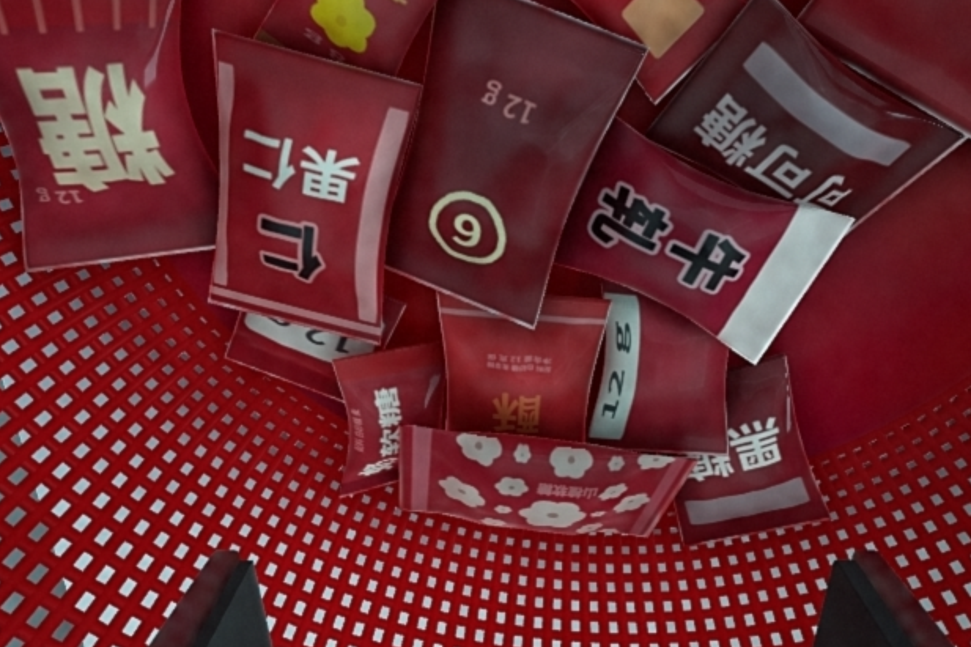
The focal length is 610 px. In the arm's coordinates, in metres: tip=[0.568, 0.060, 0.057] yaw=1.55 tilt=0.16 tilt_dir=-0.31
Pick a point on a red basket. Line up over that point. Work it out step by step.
Red basket: pixel (886, 287)
Going straight down, the gripper lands at: (546, 396)
Offset right in the picture ≈ 0.080 m
Offset up in the picture ≈ 0.025 m
Picture right, in the arm's axes = (cos(yaw), sin(yaw)) = (cos(1.55), sin(1.55)) = (0.021, 1.000)
Picture up, in the arm's axes = (-sin(yaw), cos(yaw)) = (-1.000, 0.021)
Move = offset right · picture right + offset up · picture up = 0.080 · (0.021, 1.000) + 0.025 · (-1.000, 0.021) = (-0.023, 0.081) m
New position = tip + move = (0.568, 0.060) + (-0.023, 0.081) = (0.545, 0.141) m
Length of the move = √((-0.023)² + 0.081²) = 0.084 m
Lined up already (within 0.02 m)? 0.084 ≥ 0.02, so no
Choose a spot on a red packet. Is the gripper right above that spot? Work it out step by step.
Red packet: pixel (532, 488)
Going straight down, the gripper lands at: (546, 396)
Offset right in the picture ≈ -0.003 m
Offset up in the picture ≈ -0.019 m
Picture right, in the arm's axes = (cos(yaw), sin(yaw)) = (cos(1.55), sin(1.55)) = (0.021, 1.000)
Picture up, in the arm's axes = (-sin(yaw), cos(yaw)) = (-1.000, 0.021)
Move = offset right · picture right + offset up · picture up = -0.003 · (0.021, 1.000) + (-0.019) · (-1.000, 0.021) = (0.019, -0.003) m
New position = tip + move = (0.568, 0.060) + (0.019, -0.003) = (0.587, 0.057) m
Length of the move = √(0.019² + (-0.003)²) = 0.019 m
Lined up (within 0.02 m)? 0.019 < 0.02, so yes
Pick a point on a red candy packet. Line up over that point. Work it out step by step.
Red candy packet: pixel (103, 27)
Going straight down, the gripper lands at: (546, 396)
Offset right in the picture ≈ -0.082 m
Offset up in the picture ≈ 0.081 m
Picture right, in the arm's axes = (cos(yaw), sin(yaw)) = (cos(1.55), sin(1.55)) = (0.021, 1.000)
Picture up, in the arm's axes = (-sin(yaw), cos(yaw)) = (-1.000, 0.021)
Move = offset right · picture right + offset up · picture up = -0.082 · (0.021, 1.000) + 0.081 · (-1.000, 0.021) = (-0.083, -0.080) m
New position = tip + move = (0.568, 0.060) + (-0.083, -0.080) = (0.485, -0.020) m
Length of the move = √((-0.083)² + (-0.080)²) = 0.115 m
Lined up already (within 0.02 m)? 0.115 ≥ 0.02, so no
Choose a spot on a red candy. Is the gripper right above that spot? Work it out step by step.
Red candy: pixel (716, 274)
Going straight down, the gripper lands at: (546, 396)
Offset right in the picture ≈ 0.034 m
Offset up in the picture ≈ 0.037 m
Picture right, in the arm's axes = (cos(yaw), sin(yaw)) = (cos(1.55), sin(1.55)) = (0.021, 1.000)
Picture up, in the arm's axes = (-sin(yaw), cos(yaw)) = (-1.000, 0.021)
Move = offset right · picture right + offset up · picture up = 0.034 · (0.021, 1.000) + 0.037 · (-1.000, 0.021) = (-0.036, 0.035) m
New position = tip + move = (0.568, 0.060) + (-0.036, 0.035) = (0.532, 0.095) m
Length of the move = √((-0.036)² + 0.035²) = 0.050 m
Lined up (within 0.02 m)? 0.050 ≥ 0.02, so no
